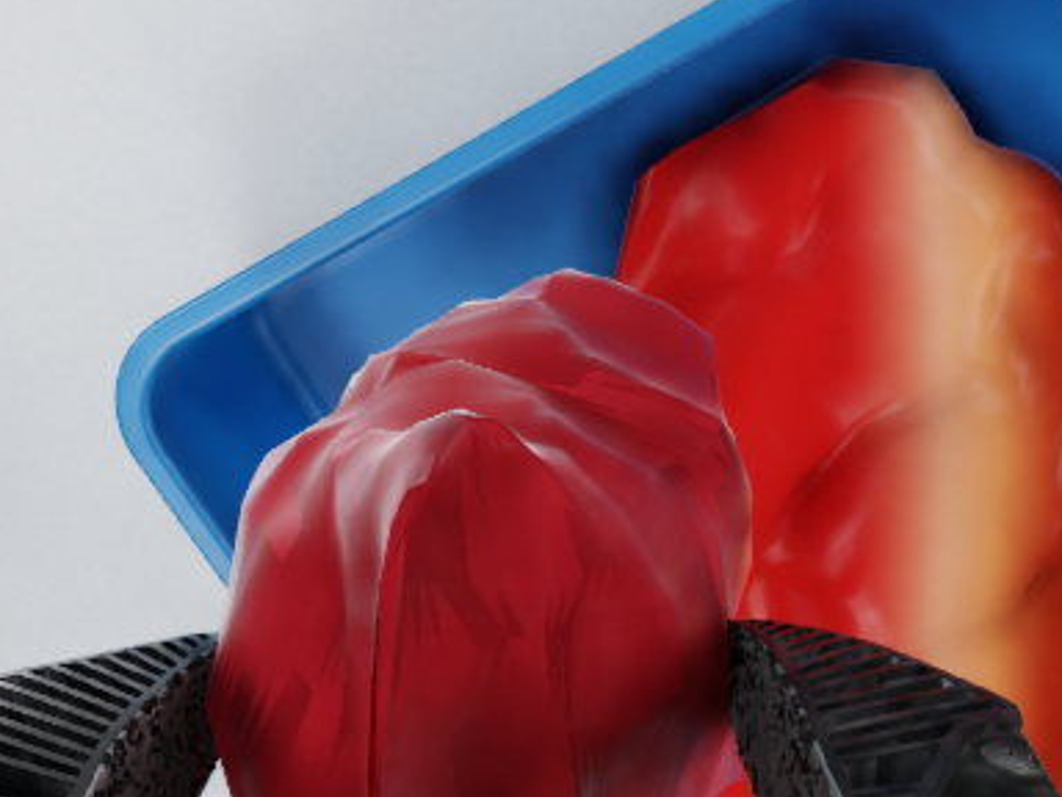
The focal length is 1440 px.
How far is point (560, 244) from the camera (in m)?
0.32
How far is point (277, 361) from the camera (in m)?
0.33
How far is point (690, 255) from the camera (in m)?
0.31
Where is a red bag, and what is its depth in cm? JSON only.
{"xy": [399, 720], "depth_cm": 15.1}
